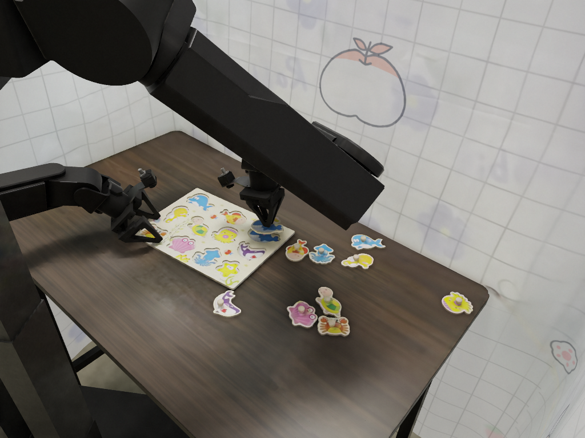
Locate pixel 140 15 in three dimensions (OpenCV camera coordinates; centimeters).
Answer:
(-13.9, -18.7, 43.2)

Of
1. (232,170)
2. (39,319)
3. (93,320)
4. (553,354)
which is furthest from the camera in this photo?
(232,170)

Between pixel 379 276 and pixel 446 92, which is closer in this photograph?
pixel 446 92

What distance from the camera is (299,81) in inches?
42.46

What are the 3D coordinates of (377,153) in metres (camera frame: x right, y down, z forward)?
(0.184, -0.143, 1.019)

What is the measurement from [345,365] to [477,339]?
41.5 cm

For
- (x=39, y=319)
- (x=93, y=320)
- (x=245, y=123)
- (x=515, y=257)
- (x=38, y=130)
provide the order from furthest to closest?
(x=38, y=130) > (x=515, y=257) > (x=93, y=320) > (x=39, y=319) > (x=245, y=123)

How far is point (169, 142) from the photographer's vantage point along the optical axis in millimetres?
1384

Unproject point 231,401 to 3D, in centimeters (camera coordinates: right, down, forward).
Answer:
(-9.6, 28.7, 74.1)

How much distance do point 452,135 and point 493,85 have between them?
0.119m

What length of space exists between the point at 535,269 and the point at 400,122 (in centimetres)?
38.5

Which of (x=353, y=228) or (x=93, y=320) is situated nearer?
(x=93, y=320)

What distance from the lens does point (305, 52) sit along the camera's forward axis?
1.035 meters

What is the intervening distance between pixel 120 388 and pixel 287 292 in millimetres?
941

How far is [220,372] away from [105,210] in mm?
414

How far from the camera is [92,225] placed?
1.066 metres

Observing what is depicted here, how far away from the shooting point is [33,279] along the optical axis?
36.62 inches

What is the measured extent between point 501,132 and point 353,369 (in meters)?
0.493

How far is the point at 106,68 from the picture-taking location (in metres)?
0.483

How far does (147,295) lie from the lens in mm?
907

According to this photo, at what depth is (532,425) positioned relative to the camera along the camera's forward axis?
104.2 centimetres

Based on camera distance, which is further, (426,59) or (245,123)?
(426,59)

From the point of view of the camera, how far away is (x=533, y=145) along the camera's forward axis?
81.6 cm
